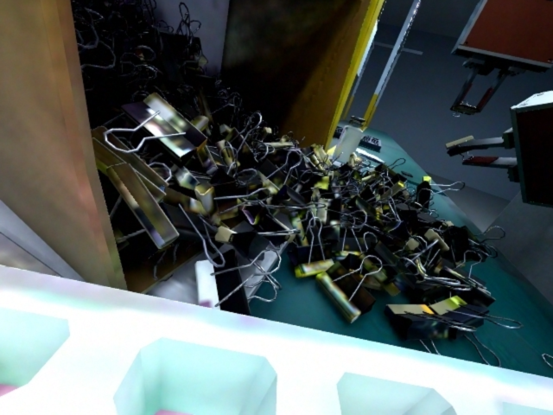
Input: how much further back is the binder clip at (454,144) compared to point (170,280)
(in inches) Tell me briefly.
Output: Estimated 11.4 inches.
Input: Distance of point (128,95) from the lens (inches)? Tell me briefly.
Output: Looks like 6.8 inches.
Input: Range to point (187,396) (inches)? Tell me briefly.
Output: Maybe 3.1 inches.
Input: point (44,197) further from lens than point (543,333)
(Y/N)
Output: N
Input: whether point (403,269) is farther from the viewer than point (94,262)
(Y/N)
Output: Y
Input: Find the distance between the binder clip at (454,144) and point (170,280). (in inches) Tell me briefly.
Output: 20.8 inches or so.
